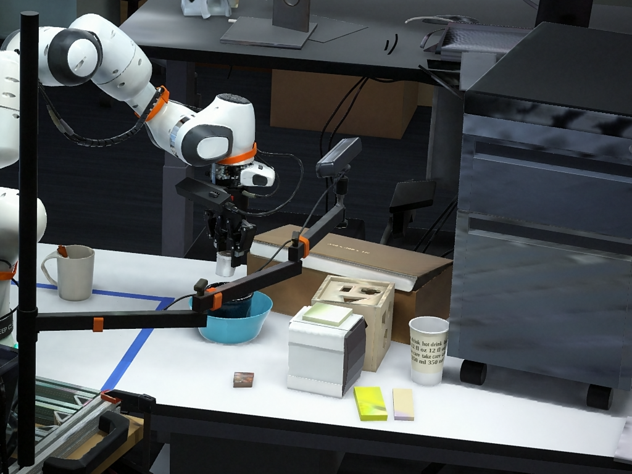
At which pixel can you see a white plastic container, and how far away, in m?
(314, 347), 3.936 m

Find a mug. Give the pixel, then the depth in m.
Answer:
[73,286], 4.335 m

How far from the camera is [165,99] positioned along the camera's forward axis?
4041 mm

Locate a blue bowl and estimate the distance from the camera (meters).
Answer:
(213, 333), 4.168 meters

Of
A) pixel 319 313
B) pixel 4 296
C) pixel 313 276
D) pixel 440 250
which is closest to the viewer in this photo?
pixel 4 296

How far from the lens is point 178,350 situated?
13.576 ft

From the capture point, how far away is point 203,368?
13.324 ft

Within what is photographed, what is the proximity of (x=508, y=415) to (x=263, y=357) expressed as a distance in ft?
1.751

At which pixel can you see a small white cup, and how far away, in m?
(226, 269), 4.149 m

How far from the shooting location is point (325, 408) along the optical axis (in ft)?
12.834

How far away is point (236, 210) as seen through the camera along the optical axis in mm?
3980

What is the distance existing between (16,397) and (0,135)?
47.3 centimetres

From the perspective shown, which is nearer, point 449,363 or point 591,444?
point 591,444

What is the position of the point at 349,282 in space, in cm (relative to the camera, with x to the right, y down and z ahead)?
(6.8, 9.4, 417.2)

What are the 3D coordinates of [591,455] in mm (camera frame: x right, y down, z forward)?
(515, 408, 3779)

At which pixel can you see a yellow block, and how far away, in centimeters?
(370,410), 388.2 centimeters

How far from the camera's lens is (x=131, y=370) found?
4041 mm

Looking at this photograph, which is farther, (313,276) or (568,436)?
(313,276)

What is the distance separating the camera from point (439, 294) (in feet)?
14.066

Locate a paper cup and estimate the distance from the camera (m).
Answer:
(427, 353), 3.999 m

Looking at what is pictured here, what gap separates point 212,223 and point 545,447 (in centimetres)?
85.8

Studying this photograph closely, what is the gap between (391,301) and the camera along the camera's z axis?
4.147 m

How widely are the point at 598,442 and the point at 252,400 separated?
2.201 ft
